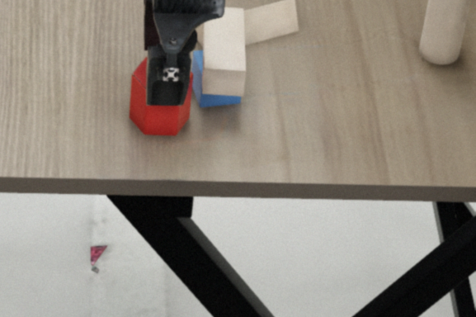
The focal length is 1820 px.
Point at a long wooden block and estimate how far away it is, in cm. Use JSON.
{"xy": [219, 37], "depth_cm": 127.9}
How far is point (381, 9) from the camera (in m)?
1.384
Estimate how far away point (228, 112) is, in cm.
128.2
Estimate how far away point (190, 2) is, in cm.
118.7
